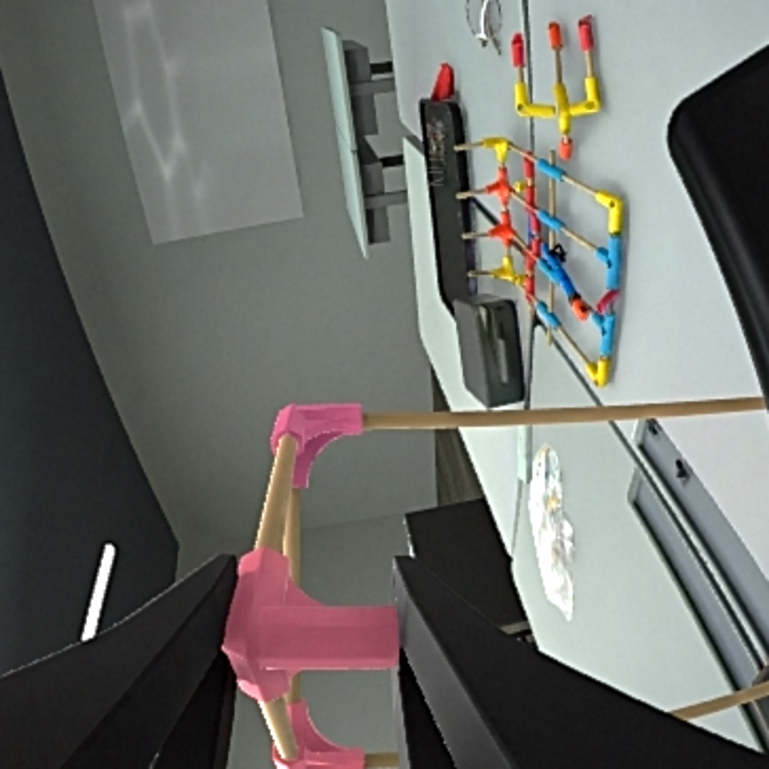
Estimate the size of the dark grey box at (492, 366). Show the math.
Actual span ≈ 13.8 cm
Opposite edges: (483, 294), (498, 407)
Span in the image = √((498 − 483)² + (407 − 294)²) = 114 px
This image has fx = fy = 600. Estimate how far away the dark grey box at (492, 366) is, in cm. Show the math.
Depth = focal length × actual span / span in the image = 600 × 13.8 / 114 = 72.6 cm
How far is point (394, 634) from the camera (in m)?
0.073
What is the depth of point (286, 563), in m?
0.093
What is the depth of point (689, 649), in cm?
33.5
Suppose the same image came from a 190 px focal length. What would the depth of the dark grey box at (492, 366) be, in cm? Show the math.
Depth = focal length × actual span / span in the image = 190 × 13.8 / 114 = 23.0 cm
